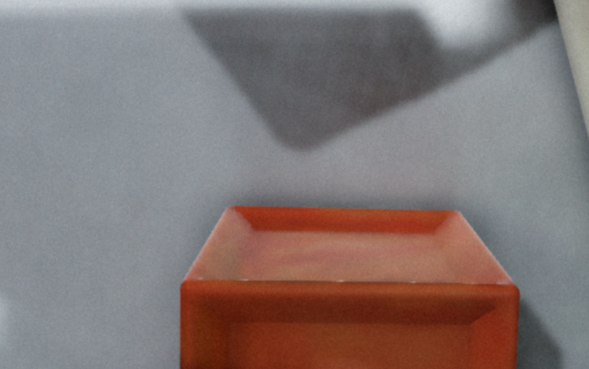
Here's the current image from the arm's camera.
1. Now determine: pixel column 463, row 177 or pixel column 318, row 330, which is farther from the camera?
Pixel column 463, row 177.
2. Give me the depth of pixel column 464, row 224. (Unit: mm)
Approx. 154 mm.
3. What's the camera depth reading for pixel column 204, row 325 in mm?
Approx. 119 mm.
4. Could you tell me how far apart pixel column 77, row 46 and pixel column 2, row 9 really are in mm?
Approx. 18 mm.
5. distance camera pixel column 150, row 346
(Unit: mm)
Approx. 178 mm.
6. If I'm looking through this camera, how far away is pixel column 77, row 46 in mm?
Approx. 166 mm.
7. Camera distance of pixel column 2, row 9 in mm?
Approx. 165 mm.
